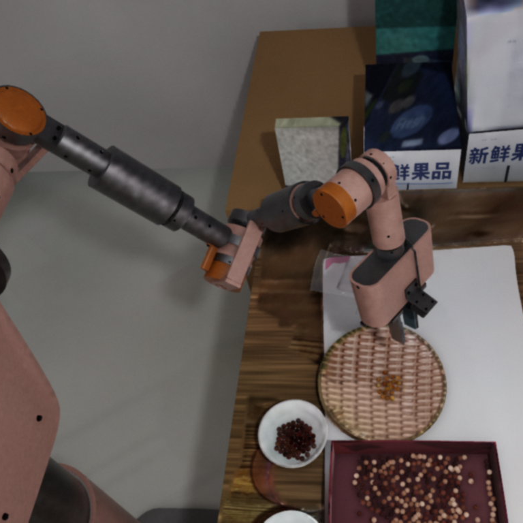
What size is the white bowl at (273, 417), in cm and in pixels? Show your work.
Real size: about 11.1 cm
Edges: (258, 433), (327, 433)
Apparent size = 327 - 258 = 69 px
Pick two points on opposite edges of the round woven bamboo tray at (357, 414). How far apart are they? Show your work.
Real size: about 21.5 cm
Edges: (318, 381), (446, 382)
Apparent size = sqrt((446 - 318)^2 + (382 - 381)^2) = 128 px
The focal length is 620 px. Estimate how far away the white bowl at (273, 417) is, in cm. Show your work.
Depth = focal length * real size / apparent size = 620 * 11.1 / 69 = 99.7 cm
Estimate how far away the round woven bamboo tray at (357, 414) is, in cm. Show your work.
Depth = focal length * real size / apparent size = 620 * 21.5 / 128 = 104.1 cm
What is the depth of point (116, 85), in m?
2.22
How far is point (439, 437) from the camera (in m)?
1.00
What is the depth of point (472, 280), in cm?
115.8
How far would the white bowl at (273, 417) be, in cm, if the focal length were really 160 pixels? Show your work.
Depth = focal length * real size / apparent size = 160 * 11.1 / 69 = 25.7 cm
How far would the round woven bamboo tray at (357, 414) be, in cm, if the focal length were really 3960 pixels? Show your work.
Depth = focal length * real size / apparent size = 3960 * 21.5 / 128 = 665.2 cm
